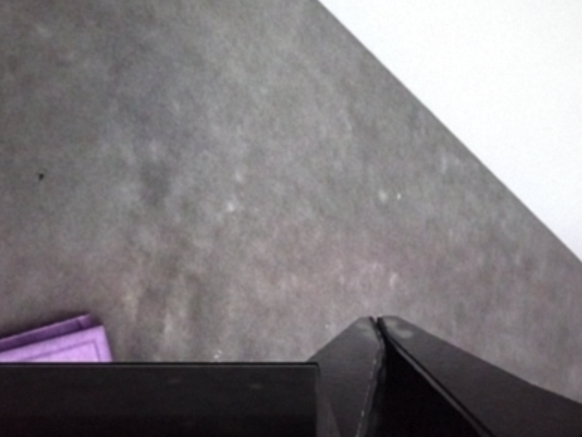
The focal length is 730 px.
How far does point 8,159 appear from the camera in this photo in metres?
0.39

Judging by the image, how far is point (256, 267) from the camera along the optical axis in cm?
48.6

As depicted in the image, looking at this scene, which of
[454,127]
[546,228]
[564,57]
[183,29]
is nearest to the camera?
[183,29]

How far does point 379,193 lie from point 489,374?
52.6 centimetres

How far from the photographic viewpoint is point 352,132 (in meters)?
0.59

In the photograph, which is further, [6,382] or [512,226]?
[512,226]

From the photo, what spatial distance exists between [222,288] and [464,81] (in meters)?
0.32

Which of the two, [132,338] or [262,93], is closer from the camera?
[132,338]

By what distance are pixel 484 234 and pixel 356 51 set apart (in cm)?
21.5

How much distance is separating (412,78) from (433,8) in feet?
0.28

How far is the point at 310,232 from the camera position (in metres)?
0.53

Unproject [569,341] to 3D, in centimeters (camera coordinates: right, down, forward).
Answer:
(28.9, 12.8, 75.4)

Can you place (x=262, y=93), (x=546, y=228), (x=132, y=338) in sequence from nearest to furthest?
(x=132, y=338), (x=262, y=93), (x=546, y=228)

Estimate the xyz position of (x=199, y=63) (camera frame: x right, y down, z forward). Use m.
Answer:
(-0.062, -0.106, 0.497)

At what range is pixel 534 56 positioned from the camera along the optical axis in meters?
0.60

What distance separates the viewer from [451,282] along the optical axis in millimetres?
635

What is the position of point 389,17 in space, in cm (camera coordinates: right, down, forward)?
(8.4, -17.0, 61.0)

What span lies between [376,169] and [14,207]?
30.9 centimetres

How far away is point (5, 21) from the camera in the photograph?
40.6 centimetres

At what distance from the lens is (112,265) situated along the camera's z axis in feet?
1.36

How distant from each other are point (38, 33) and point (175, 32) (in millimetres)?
100

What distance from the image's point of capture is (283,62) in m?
0.56

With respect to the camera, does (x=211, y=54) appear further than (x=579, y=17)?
No
